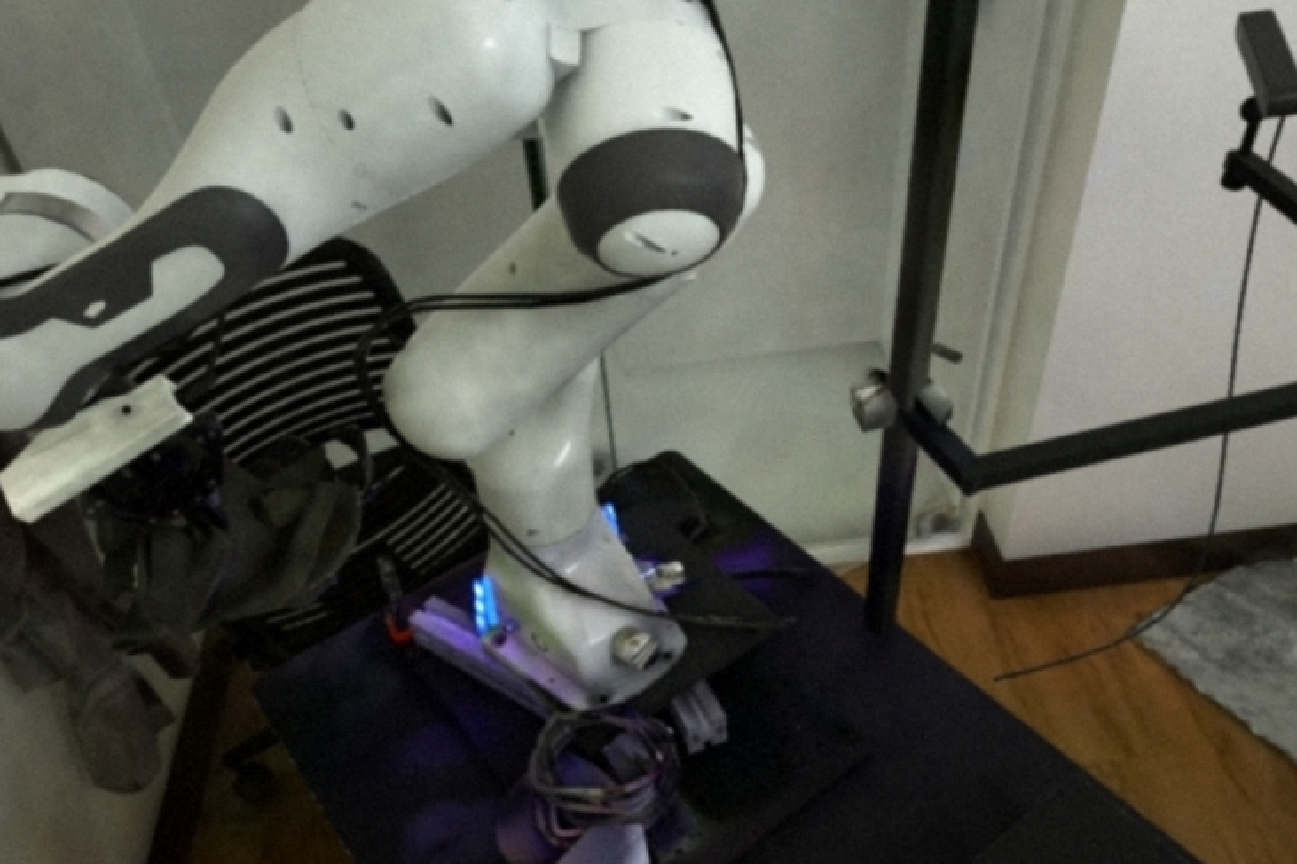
Prompt: Edge to edge, how wide is the coil at (563,731)?
Response: Approx. 13.7 centimeters

Prompt: Tell me how far into the scene the coil at (563,731) sits, measured from the camera.
Response: Approx. 102.2 centimeters

Prompt: Measure the straight-line distance from the dark grey cloth at (288,552) to the coil at (563,731).
Response: Approx. 29.8 centimeters

Prompt: depth from camera for the dark grey cloth at (288,552)
Response: Approx. 96.9 centimeters

